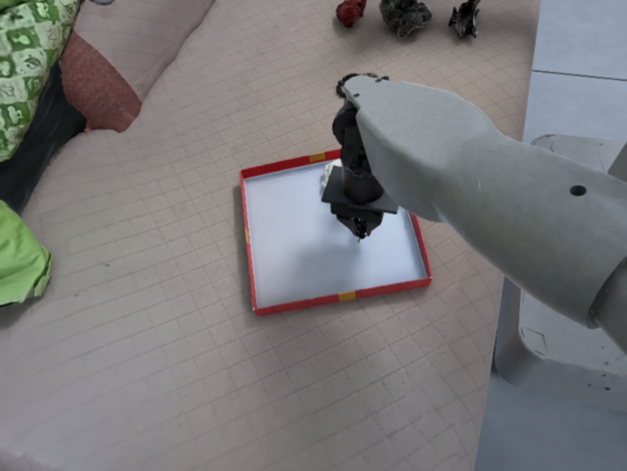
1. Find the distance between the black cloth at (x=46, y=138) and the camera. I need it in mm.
The camera is 857 mm from the black cloth at (x=46, y=138).
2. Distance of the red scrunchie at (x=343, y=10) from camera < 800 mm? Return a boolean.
False
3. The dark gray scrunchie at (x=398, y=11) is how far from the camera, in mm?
Depth: 977 mm.
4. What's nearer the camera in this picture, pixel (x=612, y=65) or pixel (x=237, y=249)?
Pixel (x=237, y=249) is closer.
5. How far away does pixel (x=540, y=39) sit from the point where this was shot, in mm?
About 1505 mm.
